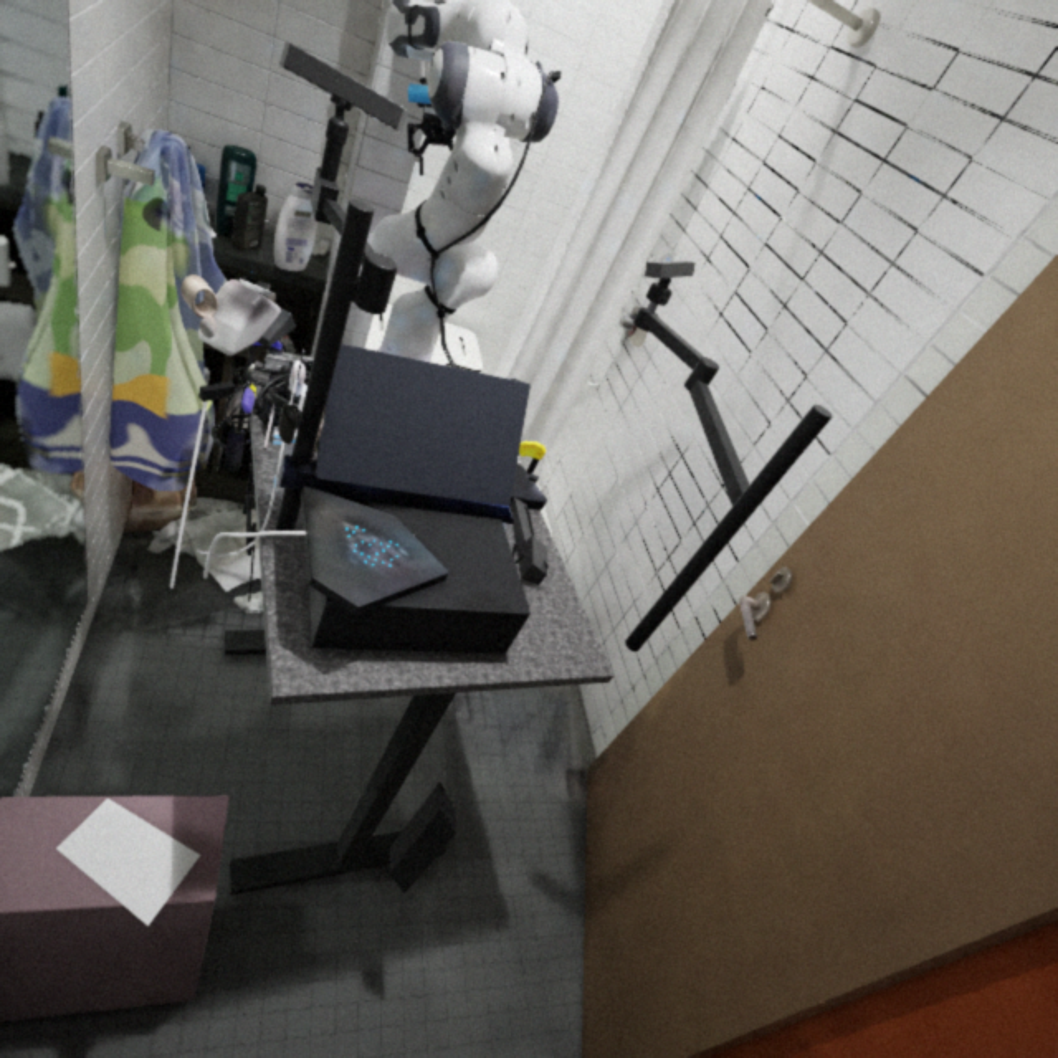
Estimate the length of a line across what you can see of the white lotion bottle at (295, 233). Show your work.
True size ≈ 19.0 cm
Opposite edges: (286, 269), (304, 199)
Apparent size = sqrt((304 - 286)^2 + (269 - 199)^2) = 72 px
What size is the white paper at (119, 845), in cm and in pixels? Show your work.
True size ≈ 20.3 cm
Opposite edges: (86, 818), (173, 890)
Apparent size = sqrt((173 - 86)^2 + (890 - 818)^2) = 113 px
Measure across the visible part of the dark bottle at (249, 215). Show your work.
True size ≈ 14.9 cm
Opposite edges: (245, 251), (253, 192)
Apparent size = sqrt((253 - 245)^2 + (251 - 192)^2) = 60 px
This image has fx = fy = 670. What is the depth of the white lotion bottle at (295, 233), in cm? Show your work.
Distance = focal length * true size / apparent size = 670 * 19.0 / 72 = 176.8 cm
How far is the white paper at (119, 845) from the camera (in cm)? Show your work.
Distance = focal length * true size / apparent size = 670 * 20.3 / 113 = 120.4 cm
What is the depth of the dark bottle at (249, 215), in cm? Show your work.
Distance = focal length * true size / apparent size = 670 * 14.9 / 60 = 166.4 cm
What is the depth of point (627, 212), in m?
1.827
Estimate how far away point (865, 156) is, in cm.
158.5
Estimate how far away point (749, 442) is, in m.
1.795
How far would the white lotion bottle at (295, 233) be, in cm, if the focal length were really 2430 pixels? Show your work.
Distance = focal length * true size / apparent size = 2430 * 19.0 / 72 = 641.2 cm
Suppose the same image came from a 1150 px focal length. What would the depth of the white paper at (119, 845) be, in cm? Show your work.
Distance = focal length * true size / apparent size = 1150 * 20.3 / 113 = 206.6 cm
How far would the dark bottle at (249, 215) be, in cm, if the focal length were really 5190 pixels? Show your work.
Distance = focal length * true size / apparent size = 5190 * 14.9 / 60 = 1288.8 cm
